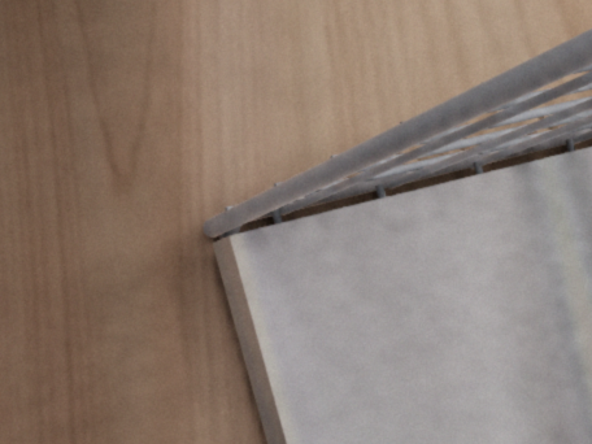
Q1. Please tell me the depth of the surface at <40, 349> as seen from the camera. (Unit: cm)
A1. 30.4 centimeters.

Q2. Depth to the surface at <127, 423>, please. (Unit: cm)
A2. 30.8 centimeters.

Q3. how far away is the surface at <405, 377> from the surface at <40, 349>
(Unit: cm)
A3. 7.5 centimeters.

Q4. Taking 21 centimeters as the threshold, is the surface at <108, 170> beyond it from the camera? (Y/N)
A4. Y.

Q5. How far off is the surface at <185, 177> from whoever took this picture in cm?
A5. 32.1 centimeters.

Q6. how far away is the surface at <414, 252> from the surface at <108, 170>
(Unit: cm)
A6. 6.6 centimeters.

